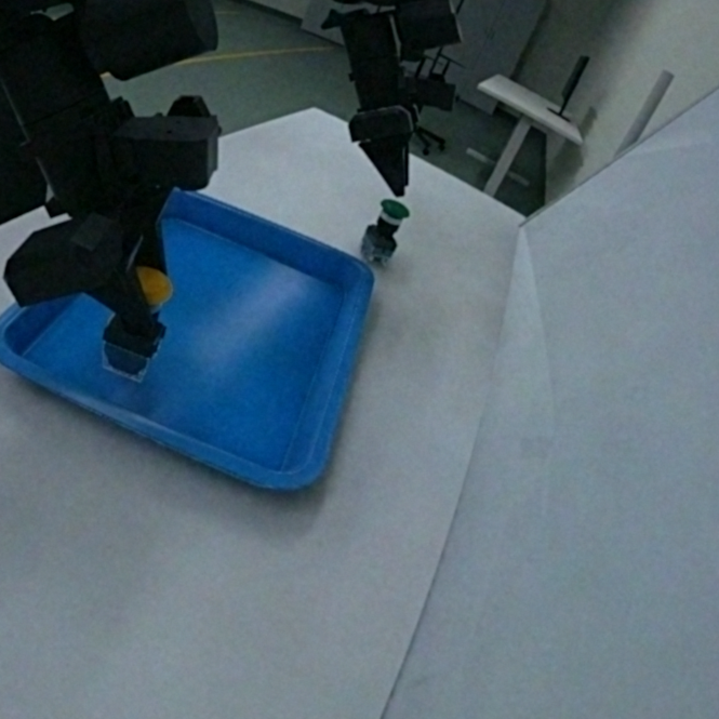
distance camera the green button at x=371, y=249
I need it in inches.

around 27.6 inches

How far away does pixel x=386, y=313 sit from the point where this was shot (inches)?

around 25.4 inches

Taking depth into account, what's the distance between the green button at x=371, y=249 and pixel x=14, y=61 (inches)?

around 19.9 inches

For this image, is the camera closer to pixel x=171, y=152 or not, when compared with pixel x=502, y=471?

yep

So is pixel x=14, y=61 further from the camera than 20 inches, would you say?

nope

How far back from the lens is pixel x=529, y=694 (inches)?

around 10.3 inches

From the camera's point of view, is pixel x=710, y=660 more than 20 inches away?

nope

